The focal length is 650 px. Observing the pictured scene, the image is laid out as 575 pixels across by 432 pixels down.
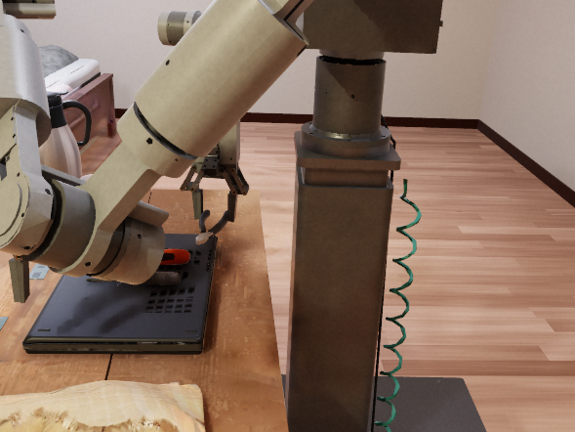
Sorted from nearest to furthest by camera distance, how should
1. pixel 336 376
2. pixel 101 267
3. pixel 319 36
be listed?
pixel 101 267
pixel 319 36
pixel 336 376

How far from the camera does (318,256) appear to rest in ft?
3.211

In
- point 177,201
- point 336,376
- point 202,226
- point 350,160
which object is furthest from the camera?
point 177,201

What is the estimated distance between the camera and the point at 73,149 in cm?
143.5

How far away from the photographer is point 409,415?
1.363 m

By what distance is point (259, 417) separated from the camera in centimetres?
81.7

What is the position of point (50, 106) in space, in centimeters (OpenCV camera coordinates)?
(-50.2, -23.2, 138.3)

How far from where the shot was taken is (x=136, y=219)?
0.573 meters

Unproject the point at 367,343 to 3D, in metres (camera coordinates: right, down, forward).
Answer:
(0.128, 0.204, 1.039)

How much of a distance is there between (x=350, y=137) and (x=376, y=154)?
0.046 m

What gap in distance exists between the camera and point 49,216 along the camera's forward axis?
1.651ft

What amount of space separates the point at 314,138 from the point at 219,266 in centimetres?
37.7

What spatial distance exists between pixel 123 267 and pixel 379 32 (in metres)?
0.417

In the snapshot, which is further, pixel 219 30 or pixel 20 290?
pixel 20 290

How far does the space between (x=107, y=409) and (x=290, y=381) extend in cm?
39.2

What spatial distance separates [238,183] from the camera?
1.225m

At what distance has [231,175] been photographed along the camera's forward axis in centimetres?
125.1

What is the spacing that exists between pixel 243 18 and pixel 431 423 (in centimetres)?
110.5

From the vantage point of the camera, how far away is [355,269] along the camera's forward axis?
3.242 ft

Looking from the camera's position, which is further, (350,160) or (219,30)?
(350,160)

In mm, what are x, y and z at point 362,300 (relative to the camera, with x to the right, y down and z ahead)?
(117, 131, 1009)

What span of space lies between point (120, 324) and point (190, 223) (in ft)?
1.493

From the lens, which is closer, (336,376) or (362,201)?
(362,201)
